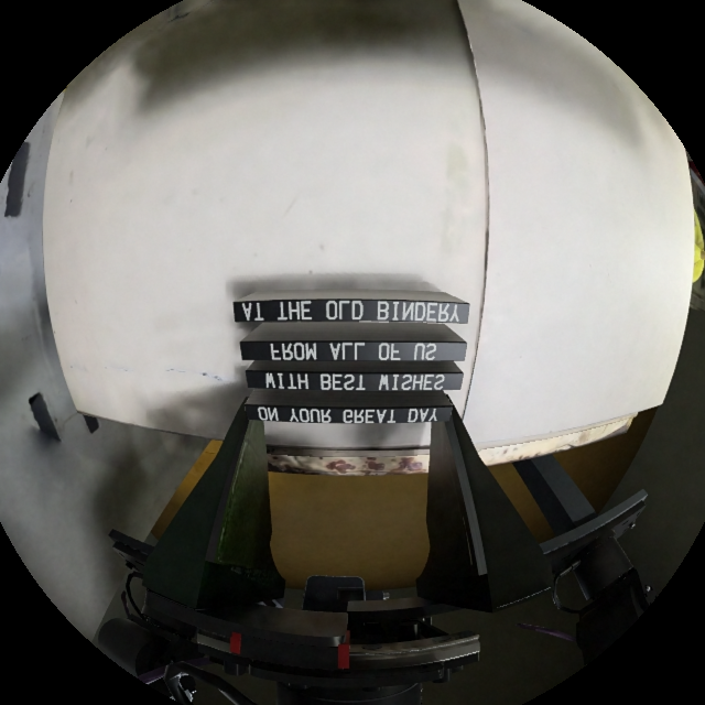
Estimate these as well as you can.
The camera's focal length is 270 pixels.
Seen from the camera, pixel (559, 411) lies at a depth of 11 cm.
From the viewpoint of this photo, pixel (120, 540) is 17 cm away.
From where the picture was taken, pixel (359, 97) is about 7 cm away.
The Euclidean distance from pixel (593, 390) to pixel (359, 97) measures 18 cm.
